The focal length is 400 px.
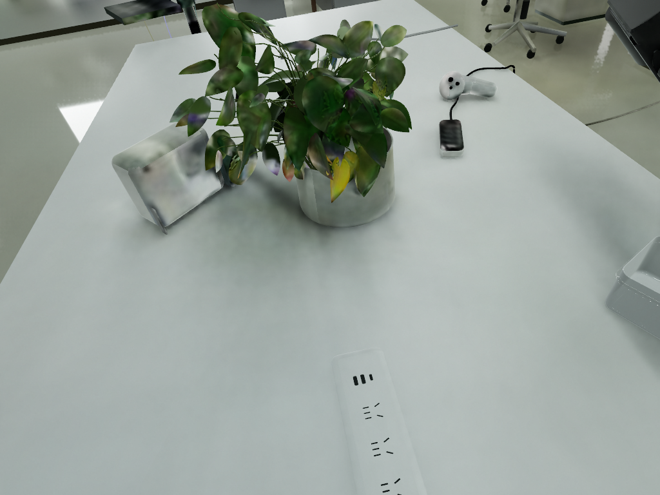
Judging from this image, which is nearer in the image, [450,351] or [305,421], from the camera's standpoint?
[305,421]

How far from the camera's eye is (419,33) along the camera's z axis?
138.9 cm

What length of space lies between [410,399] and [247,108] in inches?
17.38

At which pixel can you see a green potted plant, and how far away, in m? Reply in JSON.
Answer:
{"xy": [330, 175], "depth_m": 0.566}

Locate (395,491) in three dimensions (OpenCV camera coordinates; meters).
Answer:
(0.068, 0.252, 0.417)

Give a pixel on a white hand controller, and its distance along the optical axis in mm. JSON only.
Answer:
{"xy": [456, 88], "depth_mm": 995}

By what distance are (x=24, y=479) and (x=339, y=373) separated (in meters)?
0.391

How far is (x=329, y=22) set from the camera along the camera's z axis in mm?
1620

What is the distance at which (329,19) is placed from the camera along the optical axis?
1.657m

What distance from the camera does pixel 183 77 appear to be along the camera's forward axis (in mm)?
1374

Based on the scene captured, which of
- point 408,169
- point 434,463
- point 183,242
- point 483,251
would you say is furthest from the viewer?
point 408,169

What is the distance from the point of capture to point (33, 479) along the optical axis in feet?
1.555

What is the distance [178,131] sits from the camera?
75.7 centimetres

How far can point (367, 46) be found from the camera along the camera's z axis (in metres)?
0.628

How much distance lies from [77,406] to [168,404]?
128 millimetres

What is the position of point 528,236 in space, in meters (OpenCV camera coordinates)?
(0.324, -0.018, 0.659)

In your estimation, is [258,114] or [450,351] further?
[258,114]

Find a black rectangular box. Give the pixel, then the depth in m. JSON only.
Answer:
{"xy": [453, 131], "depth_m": 0.879}

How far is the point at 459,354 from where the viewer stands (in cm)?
52.4

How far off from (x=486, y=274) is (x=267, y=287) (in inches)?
13.39
